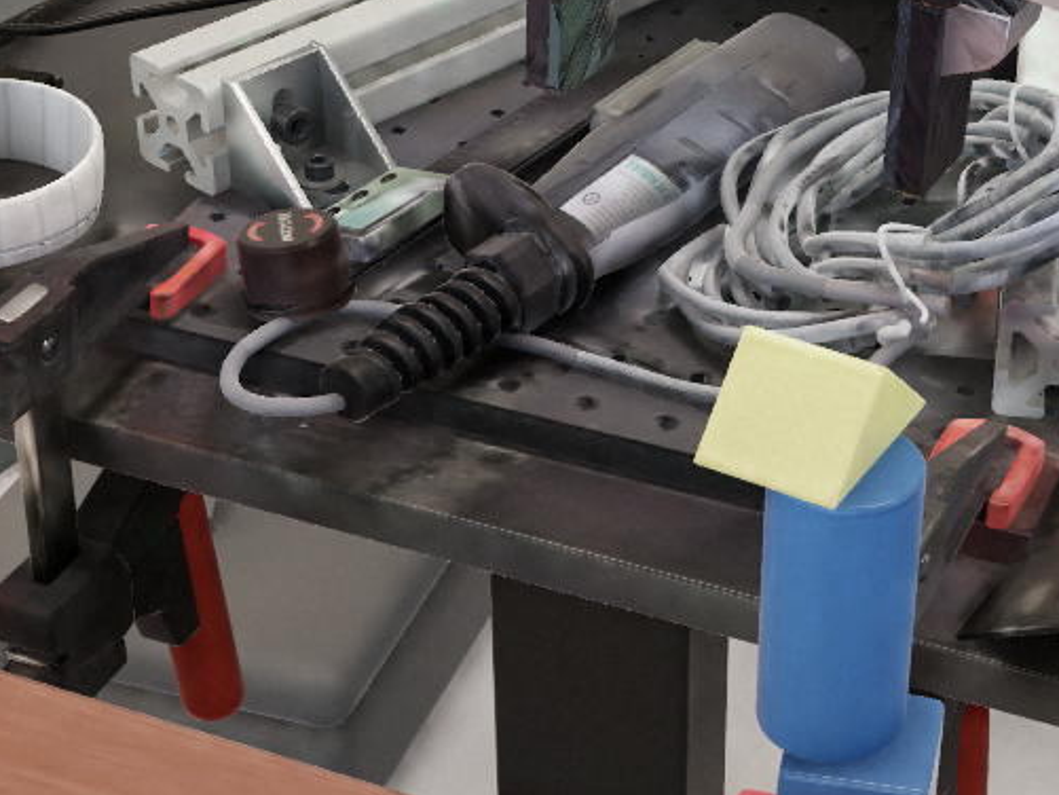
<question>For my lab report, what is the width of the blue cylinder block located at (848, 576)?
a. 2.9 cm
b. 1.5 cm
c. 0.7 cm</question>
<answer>a</answer>
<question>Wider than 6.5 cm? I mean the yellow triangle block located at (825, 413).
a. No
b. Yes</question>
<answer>a</answer>
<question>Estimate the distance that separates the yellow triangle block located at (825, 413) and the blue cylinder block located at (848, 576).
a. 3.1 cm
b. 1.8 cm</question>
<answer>a</answer>
